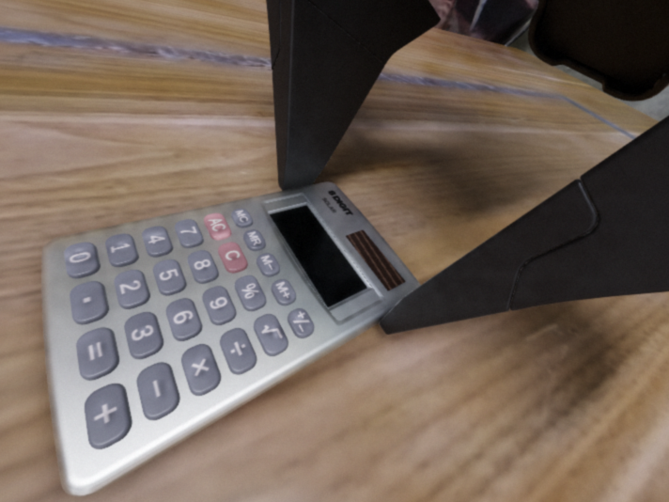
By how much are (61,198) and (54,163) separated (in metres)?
0.019

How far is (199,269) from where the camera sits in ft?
0.212

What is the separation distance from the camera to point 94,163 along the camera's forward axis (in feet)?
0.296

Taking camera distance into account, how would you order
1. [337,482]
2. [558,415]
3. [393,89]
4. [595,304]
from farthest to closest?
[393,89]
[595,304]
[558,415]
[337,482]

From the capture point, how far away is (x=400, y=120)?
0.584ft

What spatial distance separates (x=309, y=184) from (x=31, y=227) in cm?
8.2

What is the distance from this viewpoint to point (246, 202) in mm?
84

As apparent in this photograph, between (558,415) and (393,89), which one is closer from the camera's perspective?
(558,415)

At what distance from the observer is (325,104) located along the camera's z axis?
0.080 metres

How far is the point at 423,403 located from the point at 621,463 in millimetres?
58

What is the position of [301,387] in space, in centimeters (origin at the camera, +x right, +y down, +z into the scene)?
(-0.8, 3.4, 6.2)

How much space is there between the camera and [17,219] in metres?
0.071

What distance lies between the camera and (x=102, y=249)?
0.207 feet

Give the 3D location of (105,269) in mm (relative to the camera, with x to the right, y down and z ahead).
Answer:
(-54, 4, 60)

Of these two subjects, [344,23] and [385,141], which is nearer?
[344,23]

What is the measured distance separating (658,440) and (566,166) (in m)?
0.191

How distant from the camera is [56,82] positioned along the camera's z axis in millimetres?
113
